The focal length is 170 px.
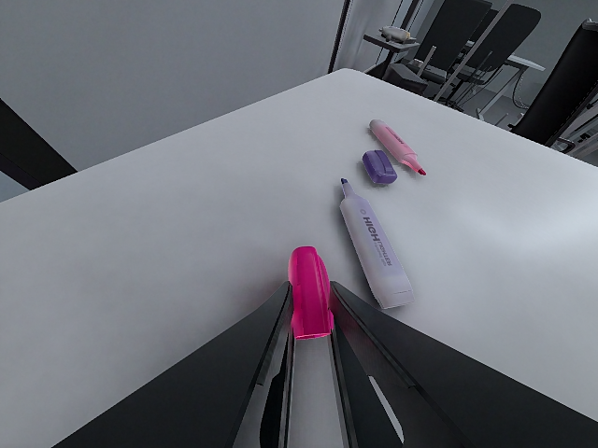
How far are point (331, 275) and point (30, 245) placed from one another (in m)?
0.17

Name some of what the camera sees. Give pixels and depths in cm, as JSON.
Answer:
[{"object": "pink cap", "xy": [315, 274], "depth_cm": 7.4}, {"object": "pink highlighter", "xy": [397, 142], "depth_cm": 21.1}, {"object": "purple cap", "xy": [375, 166], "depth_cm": 17.2}, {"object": "purple highlighter", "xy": [353, 209], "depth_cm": 13.3}]

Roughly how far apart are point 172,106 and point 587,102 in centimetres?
126.6

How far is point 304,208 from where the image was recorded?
14.1 cm

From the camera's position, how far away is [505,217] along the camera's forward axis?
185mm

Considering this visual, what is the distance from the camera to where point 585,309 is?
0.14 metres

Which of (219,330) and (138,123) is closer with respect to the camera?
(219,330)

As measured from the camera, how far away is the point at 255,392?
25mm

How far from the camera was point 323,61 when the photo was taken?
1100 mm

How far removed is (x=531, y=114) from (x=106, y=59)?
1.58 metres

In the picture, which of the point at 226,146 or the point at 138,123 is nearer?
the point at 226,146

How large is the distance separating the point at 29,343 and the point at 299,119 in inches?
10.54

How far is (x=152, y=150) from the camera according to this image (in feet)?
0.48

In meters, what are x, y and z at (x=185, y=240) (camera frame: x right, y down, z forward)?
(-0.071, 0.010, 0.109)

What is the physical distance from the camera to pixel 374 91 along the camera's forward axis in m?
0.35

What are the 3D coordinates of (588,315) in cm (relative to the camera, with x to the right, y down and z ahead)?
(22.0, 7.0, 13.2)

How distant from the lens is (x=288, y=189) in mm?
151

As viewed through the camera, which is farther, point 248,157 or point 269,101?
point 269,101
